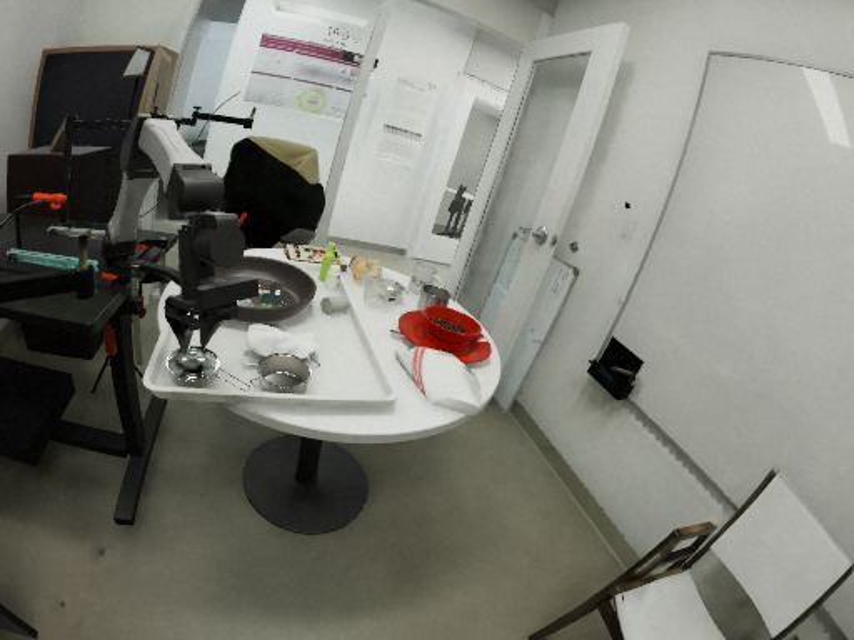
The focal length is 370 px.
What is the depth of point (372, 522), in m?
1.192
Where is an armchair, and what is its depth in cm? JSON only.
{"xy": [771, 564], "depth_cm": 57.9}
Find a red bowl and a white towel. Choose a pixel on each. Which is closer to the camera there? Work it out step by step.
Red bowl: pixel (456, 317), depth ≈ 105.7 cm
White towel: pixel (454, 384), depth ≈ 73.9 cm
Depths: 73.9 < 105.7
Closer to the camera: white towel
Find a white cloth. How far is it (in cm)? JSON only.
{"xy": [269, 339], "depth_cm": 66.0}
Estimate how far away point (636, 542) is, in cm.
118.8
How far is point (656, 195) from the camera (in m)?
1.309
